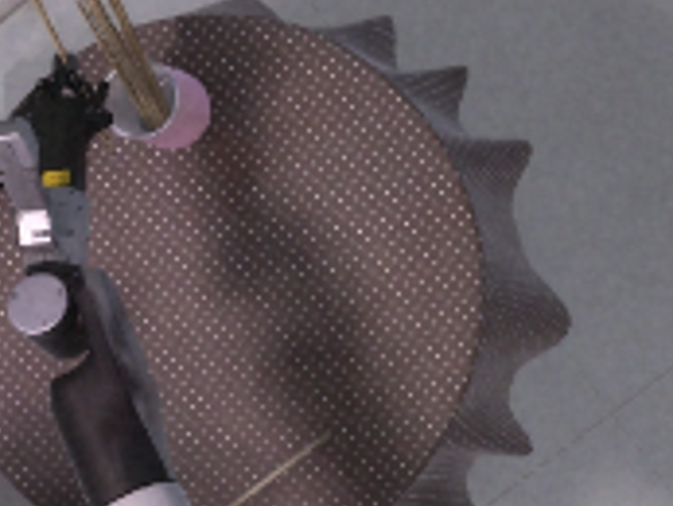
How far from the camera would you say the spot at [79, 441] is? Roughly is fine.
~2.0 metres.
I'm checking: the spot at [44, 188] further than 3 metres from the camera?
No.
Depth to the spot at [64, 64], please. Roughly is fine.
~2.2 metres.
